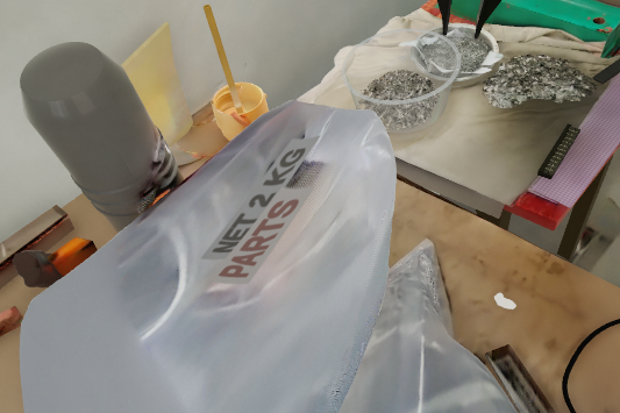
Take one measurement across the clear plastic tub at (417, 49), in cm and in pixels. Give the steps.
Real size ≈ 13.6 cm
Opposite edges: (343, 81), (452, 81)
Size in pixels = 452 - 343 = 109 px
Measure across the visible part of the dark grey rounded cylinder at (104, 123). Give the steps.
Real size ≈ 9.6 cm
Opposite edges: (58, 158), (139, 97)
Size in pixels = √((139 - 58)² + (158 - 97)²) = 101 px
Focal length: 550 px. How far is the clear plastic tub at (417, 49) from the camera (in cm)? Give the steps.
Distance = focal length · real size / size in pixels = 550 · 13.6 / 109 = 68.6 cm
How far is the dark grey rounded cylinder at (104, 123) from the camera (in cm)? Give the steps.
Distance = focal length · real size / size in pixels = 550 · 9.6 / 101 = 52.3 cm
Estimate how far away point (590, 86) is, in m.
0.733
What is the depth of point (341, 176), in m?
0.499
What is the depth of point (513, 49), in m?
0.792
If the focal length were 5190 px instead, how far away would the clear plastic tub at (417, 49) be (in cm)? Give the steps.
Distance = focal length · real size / size in pixels = 5190 · 13.6 / 109 = 647.6 cm
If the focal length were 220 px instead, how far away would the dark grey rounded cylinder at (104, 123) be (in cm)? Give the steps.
Distance = focal length · real size / size in pixels = 220 · 9.6 / 101 = 20.9 cm
